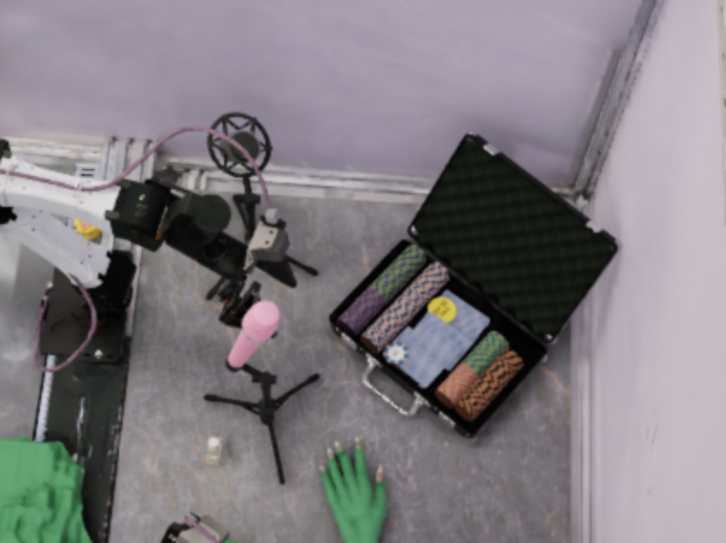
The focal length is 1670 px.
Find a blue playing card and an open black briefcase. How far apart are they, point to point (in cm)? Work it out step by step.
Blue playing card: at (426, 354), depth ≈ 264.3 cm
Open black briefcase: at (544, 261), depth ≈ 260.5 cm
Gap in the image plane ≈ 23.3 cm
Depth gap = 264.3 - 260.5 = 3.8 cm
Distance = sqrt(gap in the image plane^2 + depth gap^2) = sqrt(23.3^2 + 3.8^2) = 23.6 cm
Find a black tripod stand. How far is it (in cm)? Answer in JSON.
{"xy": [268, 405], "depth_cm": 254.2}
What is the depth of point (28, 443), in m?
2.578
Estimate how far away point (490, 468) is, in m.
2.594
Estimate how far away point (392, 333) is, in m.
2.648
